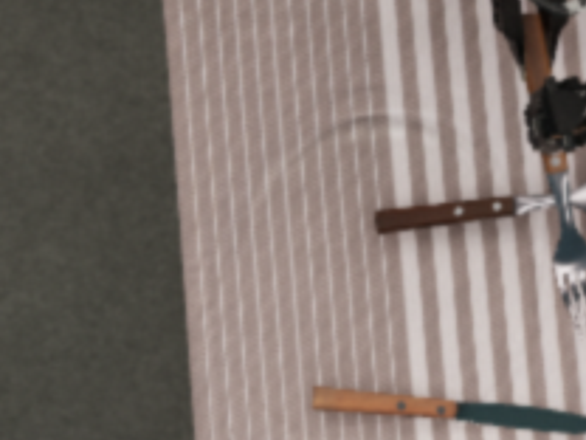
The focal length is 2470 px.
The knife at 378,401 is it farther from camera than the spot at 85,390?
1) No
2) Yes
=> 1
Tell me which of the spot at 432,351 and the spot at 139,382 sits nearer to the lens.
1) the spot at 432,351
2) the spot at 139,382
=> 1
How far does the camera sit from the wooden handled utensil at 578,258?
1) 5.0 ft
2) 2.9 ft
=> 1
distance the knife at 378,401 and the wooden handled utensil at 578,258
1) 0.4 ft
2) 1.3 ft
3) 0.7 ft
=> 3
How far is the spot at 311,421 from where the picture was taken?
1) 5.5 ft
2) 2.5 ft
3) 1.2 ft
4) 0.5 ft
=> 1
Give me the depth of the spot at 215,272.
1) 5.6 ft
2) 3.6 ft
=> 1
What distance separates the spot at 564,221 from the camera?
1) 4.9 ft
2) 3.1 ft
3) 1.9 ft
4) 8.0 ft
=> 1
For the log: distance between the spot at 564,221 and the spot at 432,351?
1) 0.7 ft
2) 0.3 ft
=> 1
